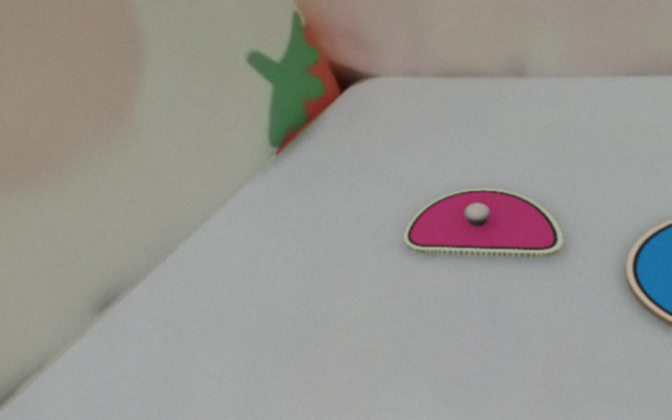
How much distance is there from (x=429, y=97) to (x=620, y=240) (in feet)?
0.691

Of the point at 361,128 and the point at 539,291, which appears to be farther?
the point at 361,128

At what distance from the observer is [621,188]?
0.203 metres

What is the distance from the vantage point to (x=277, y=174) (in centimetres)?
32.0

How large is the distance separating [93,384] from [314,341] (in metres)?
0.132

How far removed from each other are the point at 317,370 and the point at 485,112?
0.237m

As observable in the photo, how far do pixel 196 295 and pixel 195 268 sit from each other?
27mm

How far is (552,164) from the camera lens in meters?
0.232

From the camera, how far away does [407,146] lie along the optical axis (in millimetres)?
294

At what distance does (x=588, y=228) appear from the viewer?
0.191m

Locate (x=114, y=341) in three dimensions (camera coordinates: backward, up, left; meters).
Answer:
(-0.229, -0.082, 0.138)

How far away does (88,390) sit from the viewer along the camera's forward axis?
20.7 centimetres

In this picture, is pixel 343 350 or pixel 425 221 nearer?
pixel 343 350

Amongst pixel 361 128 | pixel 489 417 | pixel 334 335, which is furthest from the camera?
pixel 361 128

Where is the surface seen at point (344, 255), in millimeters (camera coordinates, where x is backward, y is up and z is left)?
(-226, -28, -6)

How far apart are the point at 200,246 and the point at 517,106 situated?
0.887 ft

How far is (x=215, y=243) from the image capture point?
0.898 ft

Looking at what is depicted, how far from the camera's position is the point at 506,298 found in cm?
17.5

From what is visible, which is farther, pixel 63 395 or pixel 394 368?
pixel 63 395

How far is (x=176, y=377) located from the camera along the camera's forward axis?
196 mm

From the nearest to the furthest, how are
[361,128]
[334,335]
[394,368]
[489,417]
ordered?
[489,417] → [394,368] → [334,335] → [361,128]

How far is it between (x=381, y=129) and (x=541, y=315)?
207 millimetres

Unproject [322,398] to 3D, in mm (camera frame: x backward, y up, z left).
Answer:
(-165, -85, 6)
